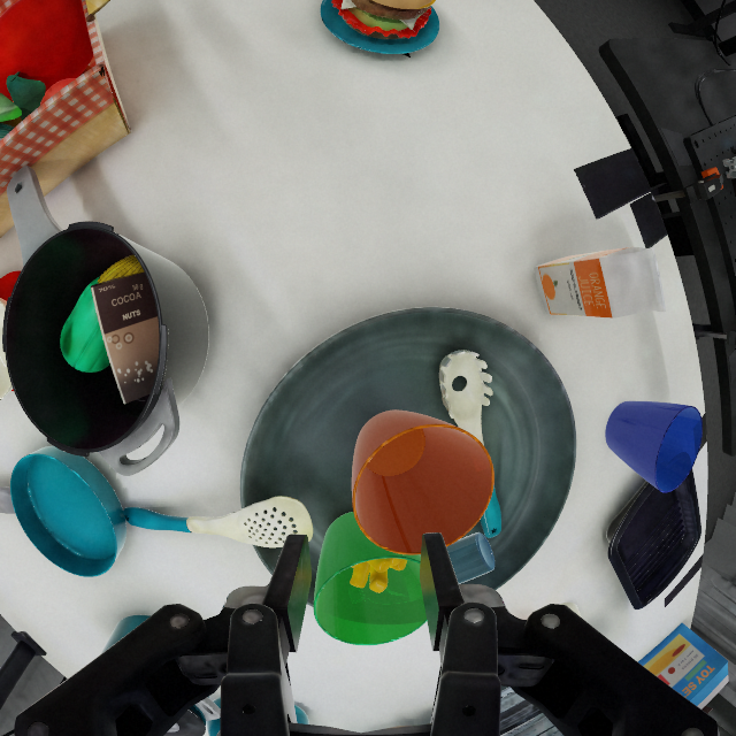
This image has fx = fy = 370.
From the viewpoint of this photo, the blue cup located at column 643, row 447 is 9.5 in away.
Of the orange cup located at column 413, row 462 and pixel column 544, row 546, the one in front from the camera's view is the orange cup located at column 413, row 462.
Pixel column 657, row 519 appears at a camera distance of 13.7 in.
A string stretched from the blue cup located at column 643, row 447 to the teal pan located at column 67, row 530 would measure 19.6 in.
